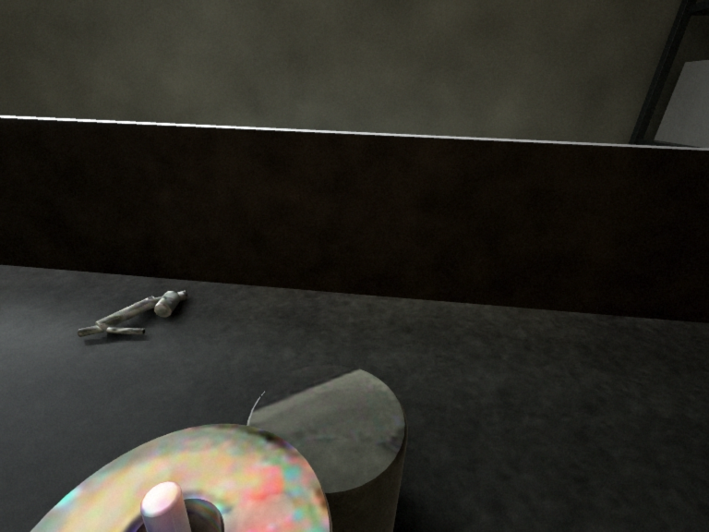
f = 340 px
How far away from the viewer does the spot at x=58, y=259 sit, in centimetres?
50.5 cm
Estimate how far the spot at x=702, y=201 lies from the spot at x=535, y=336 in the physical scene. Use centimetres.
23.2 cm
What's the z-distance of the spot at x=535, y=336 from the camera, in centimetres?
40.8 cm
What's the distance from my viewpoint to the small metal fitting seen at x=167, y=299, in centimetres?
41.4 cm
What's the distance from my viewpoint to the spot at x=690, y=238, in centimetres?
39.8 cm
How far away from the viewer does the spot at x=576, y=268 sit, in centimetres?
42.8 cm
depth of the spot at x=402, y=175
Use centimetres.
39.9 cm
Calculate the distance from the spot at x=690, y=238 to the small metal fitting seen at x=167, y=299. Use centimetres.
62.6 cm
